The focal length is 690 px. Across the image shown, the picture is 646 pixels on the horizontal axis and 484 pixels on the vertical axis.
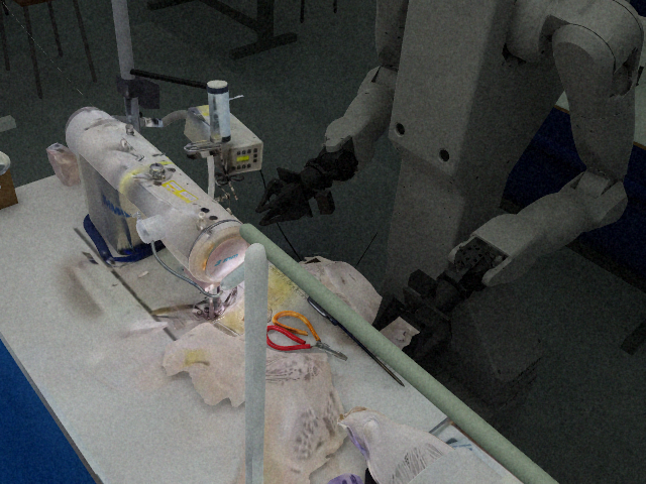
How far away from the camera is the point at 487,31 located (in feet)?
3.783

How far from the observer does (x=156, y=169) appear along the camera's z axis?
1.302 meters

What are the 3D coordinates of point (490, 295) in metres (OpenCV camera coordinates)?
(0.463, 0.150, 1.902)

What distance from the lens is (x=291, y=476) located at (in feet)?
3.592

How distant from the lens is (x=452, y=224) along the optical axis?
1.474 meters

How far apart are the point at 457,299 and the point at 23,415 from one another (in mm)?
892

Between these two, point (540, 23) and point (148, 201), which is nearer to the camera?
point (540, 23)

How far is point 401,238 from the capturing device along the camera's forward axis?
5.330 ft

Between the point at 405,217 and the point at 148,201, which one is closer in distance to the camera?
the point at 148,201

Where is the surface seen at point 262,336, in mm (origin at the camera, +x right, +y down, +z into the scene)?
(-45, 71, 520)

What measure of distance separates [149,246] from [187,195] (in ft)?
0.868

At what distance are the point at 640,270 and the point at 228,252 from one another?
135.1 cm

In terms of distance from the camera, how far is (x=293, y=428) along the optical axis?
1.145 m

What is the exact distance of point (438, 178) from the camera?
1429 millimetres

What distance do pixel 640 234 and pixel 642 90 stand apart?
0.631m

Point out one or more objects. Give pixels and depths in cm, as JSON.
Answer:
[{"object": "dark blue curved band", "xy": [92, 233], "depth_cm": 150.7}, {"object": "pole", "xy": [416, 373], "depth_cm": 39.5}]

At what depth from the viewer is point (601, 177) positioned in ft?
4.659

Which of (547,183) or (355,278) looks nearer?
(355,278)
